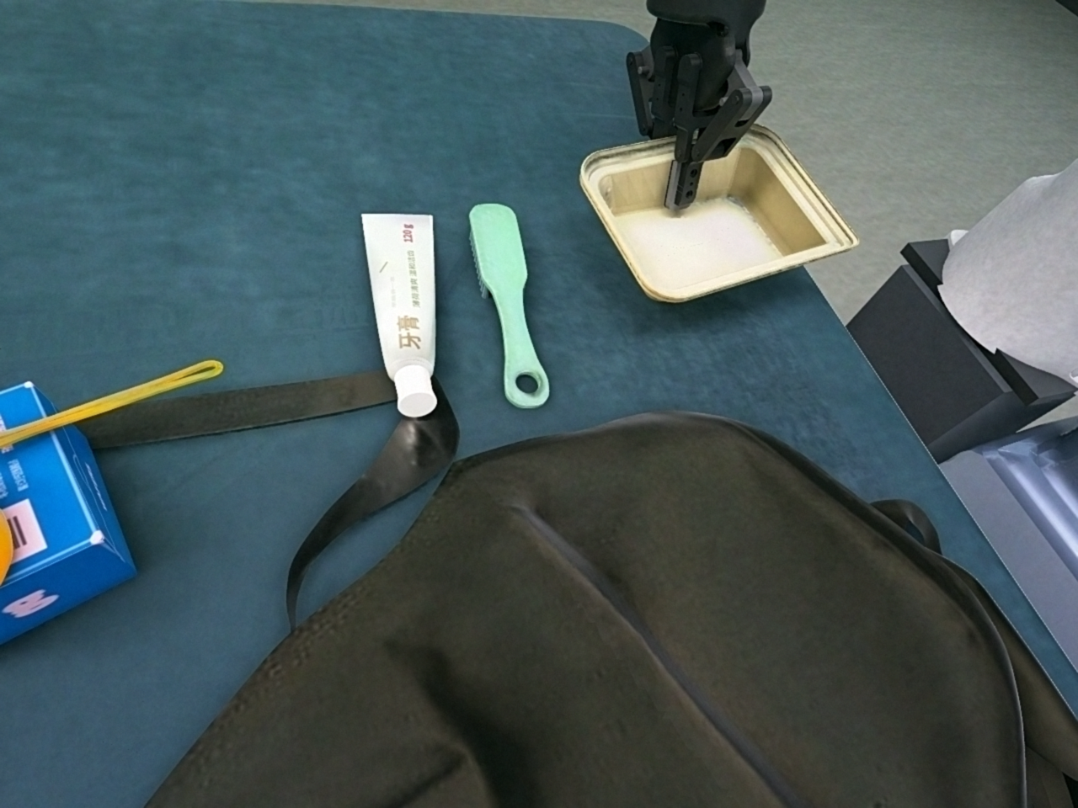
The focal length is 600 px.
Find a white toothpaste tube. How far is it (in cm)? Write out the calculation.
Location: (391, 248)
Opposite edges: (373, 298), (435, 295)
Size in pixels = sqrt((435 - 373)^2 + (298 - 295)^2) = 62 px
Physical size: about 4.0 cm
Depth = focal length * physical size / size in pixels = 600 * 4.0 / 62 = 38.7 cm
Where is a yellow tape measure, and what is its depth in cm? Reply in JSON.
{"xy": [93, 409], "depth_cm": 27.9}
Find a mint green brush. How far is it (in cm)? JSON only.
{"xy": [493, 261], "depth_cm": 42.4}
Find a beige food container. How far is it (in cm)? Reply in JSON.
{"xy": [779, 199], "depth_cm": 46.9}
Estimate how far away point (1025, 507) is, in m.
0.487
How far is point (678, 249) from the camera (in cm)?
46.0
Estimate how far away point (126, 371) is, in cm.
35.1
